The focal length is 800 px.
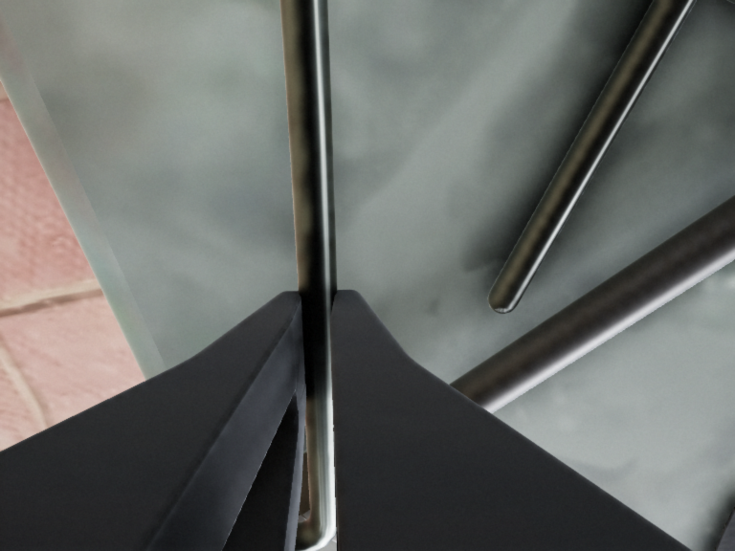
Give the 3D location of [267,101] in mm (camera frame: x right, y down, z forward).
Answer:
(-16, -28, 129)

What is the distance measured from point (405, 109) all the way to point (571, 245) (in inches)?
1.57

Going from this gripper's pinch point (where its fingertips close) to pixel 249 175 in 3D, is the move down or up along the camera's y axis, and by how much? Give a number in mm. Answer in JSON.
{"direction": "up", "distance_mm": 25}

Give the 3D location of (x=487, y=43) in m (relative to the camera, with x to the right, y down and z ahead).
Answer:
(0.019, -0.036, 0.125)

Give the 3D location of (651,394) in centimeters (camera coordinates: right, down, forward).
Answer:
(5.8, 2.4, 16.2)

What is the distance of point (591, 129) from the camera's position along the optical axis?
0.415ft

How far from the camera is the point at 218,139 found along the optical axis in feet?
0.436

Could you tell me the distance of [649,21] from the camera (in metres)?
0.118

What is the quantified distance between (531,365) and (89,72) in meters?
0.089

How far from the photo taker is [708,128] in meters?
0.132

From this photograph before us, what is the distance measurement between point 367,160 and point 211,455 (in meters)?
0.088

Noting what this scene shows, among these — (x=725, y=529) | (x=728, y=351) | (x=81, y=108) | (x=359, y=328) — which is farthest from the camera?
(x=725, y=529)

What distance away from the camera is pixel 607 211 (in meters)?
0.140

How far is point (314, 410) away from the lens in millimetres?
111

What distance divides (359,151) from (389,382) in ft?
0.243

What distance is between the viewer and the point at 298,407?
9.8cm

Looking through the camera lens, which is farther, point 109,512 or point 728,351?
point 728,351

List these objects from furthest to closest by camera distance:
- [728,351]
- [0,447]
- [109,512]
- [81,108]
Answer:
1. [0,447]
2. [728,351]
3. [81,108]
4. [109,512]

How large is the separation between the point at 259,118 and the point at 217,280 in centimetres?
3.3

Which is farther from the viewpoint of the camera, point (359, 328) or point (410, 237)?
point (410, 237)

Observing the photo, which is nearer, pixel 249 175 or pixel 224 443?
pixel 224 443

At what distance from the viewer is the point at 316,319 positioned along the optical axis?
4.04 inches

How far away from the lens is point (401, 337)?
0.507 ft

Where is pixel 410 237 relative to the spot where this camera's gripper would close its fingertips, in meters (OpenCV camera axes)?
(0.014, -0.014, 0.032)

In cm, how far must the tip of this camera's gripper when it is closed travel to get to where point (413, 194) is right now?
3.8

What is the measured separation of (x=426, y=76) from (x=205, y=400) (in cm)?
8.0

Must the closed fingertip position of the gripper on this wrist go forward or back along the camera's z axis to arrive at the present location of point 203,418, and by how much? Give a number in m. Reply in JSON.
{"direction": "back", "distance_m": 0.052}
